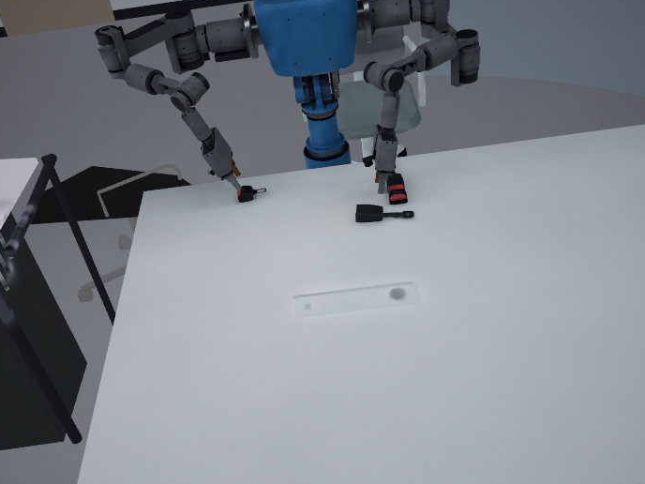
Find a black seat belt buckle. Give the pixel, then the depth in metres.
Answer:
(361,215), 1.942 metres

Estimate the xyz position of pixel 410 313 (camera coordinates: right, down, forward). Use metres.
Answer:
(0.206, 0.169, 1.662)

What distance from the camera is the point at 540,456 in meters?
1.327

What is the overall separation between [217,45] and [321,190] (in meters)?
0.559

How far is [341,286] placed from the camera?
5.796ft

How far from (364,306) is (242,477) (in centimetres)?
51.9

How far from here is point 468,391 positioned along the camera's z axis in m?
1.464

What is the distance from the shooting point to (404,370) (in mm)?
1531

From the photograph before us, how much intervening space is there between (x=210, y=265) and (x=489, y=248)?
0.736m

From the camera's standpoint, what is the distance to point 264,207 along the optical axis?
207.9cm

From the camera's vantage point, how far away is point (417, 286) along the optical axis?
1.732 meters

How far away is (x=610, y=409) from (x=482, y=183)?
0.822 metres

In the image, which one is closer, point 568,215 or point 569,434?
point 569,434

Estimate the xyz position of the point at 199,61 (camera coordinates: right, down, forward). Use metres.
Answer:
(-0.389, -0.570, 2.231)

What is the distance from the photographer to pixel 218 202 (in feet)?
6.999

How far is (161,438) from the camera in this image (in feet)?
4.812

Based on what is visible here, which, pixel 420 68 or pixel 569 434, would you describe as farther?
pixel 420 68

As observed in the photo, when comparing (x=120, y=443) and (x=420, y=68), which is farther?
(x=420, y=68)
